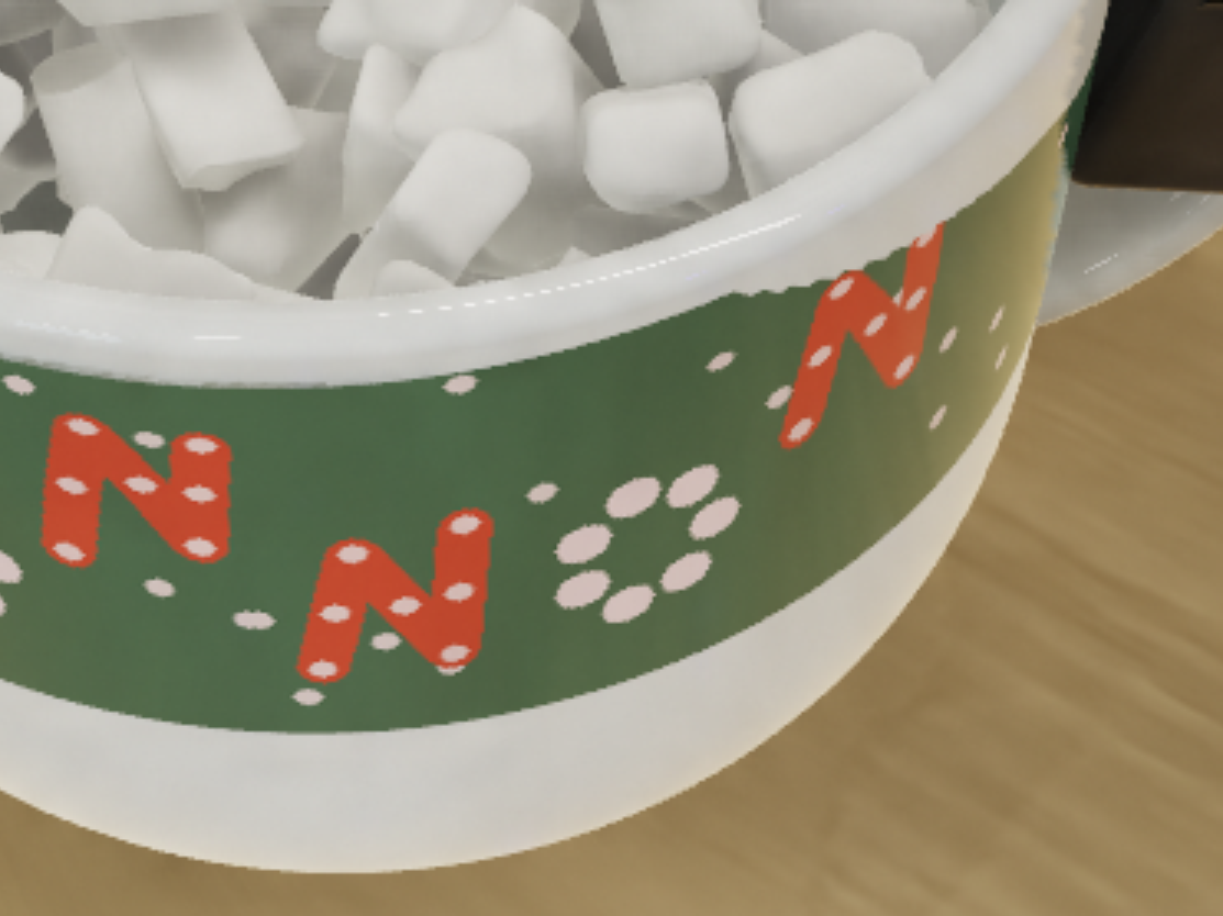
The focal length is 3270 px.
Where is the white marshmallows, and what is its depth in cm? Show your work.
Position in the image: (641, 176)
Edges: (584, 161), (724, 126)
Span in pixels = sqrt((724 - 584)^2 + (161 - 126)^2) = 144 px
True span: about 1.1 cm
Depth = focal length * true span / span in pixels = 3270 * 1.1 / 144 = 25.0 cm
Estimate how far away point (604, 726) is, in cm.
24.6
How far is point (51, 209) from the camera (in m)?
0.318
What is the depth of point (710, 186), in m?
0.237
